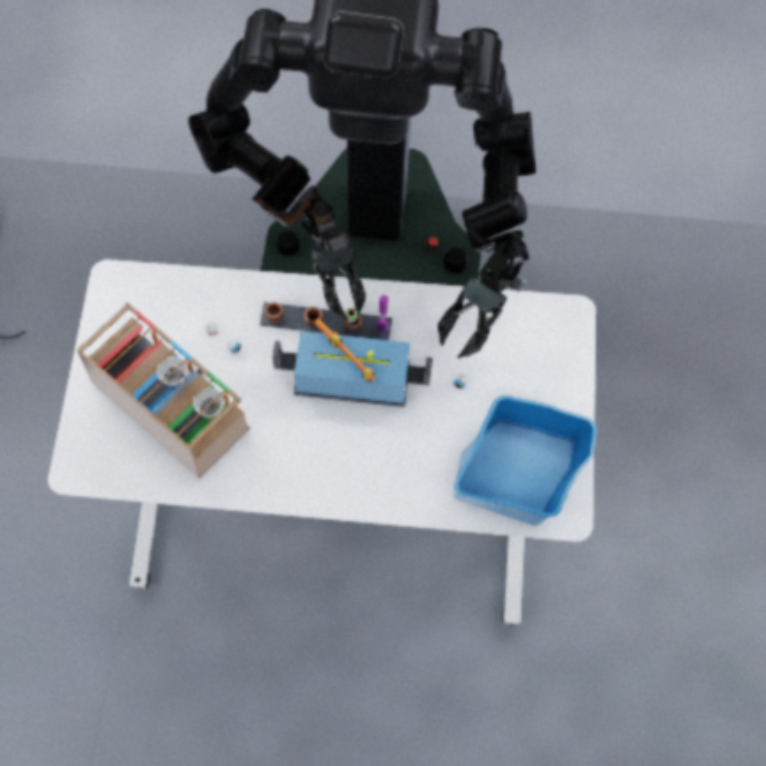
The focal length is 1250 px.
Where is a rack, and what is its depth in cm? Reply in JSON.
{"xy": [125, 378], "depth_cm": 275.1}
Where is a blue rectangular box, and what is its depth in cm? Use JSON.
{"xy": [343, 383], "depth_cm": 274.9}
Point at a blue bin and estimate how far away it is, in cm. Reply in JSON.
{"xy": [527, 438], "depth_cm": 276.2}
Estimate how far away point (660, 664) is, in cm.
333.7
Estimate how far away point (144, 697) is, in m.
3.350
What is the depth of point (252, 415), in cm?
281.7
